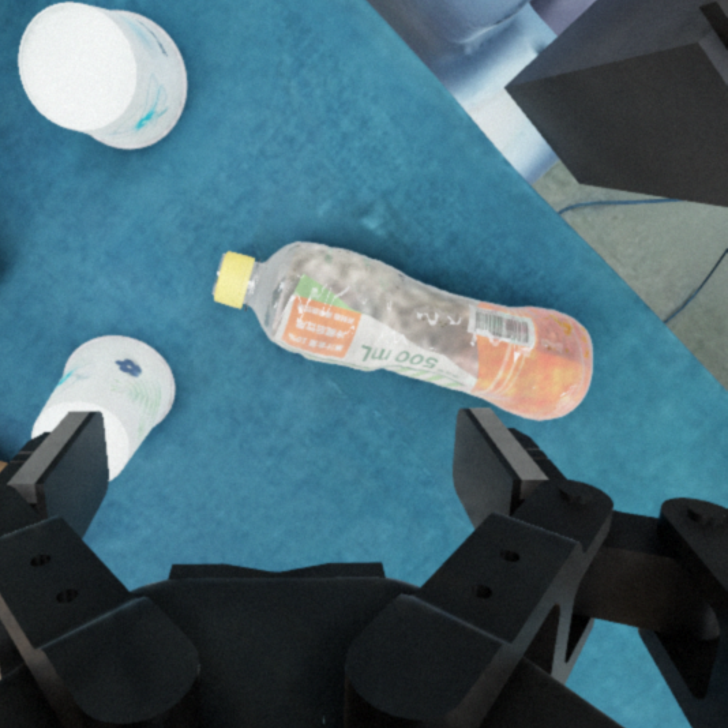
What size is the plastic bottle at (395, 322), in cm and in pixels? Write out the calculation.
True span ≈ 19.7 cm
Edge pixels: (248, 282), (591, 376)
Span in pixels = √((591 − 248)² + (376 − 282)²) = 356 px
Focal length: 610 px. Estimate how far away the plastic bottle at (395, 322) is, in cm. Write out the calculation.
Distance from the camera = focal length × true span / span in pixels = 610 × 19.7 / 356 = 33.8 cm
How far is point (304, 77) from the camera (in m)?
0.35
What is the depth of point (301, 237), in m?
0.38
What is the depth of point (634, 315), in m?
0.40
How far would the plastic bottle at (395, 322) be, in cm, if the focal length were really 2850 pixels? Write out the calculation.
Distance from the camera = focal length × true span / span in pixels = 2850 × 19.7 / 356 = 157.7 cm
